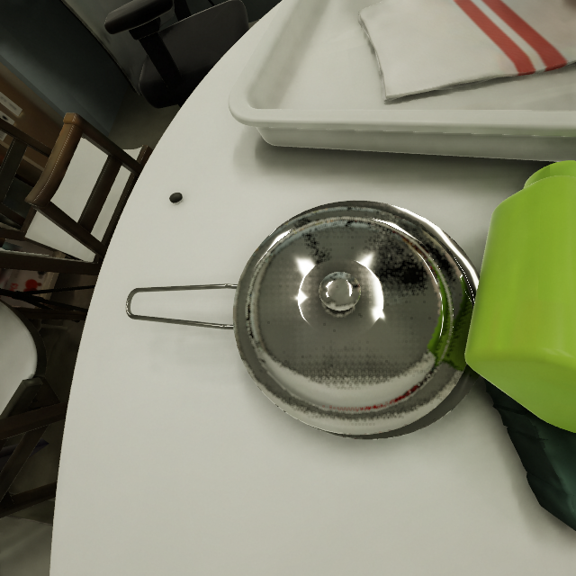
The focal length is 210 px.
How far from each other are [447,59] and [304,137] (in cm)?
11.1

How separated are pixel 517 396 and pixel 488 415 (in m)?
0.034

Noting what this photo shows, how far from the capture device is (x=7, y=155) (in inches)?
28.38

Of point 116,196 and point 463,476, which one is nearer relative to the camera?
point 463,476

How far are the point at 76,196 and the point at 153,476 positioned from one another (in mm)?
1099

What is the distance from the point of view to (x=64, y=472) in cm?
11.9

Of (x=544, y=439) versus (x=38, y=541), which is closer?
(x=544, y=439)

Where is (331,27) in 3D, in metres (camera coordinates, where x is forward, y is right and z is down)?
(0.194, 0.040, -0.241)

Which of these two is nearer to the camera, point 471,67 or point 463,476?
point 463,476

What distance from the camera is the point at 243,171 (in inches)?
6.52

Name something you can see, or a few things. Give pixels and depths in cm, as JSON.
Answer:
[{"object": "round metal container", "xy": [468, 272], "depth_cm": 8.2}]

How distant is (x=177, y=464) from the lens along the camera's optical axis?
0.108 m

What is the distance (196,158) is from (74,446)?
0.715 feet

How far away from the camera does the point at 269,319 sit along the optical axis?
8.7 cm

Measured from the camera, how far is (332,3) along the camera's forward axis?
0.680 feet

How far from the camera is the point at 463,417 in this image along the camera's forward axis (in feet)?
0.296

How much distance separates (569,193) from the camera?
7.4cm

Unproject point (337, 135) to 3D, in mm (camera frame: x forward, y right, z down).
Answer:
(136, 32, -99)
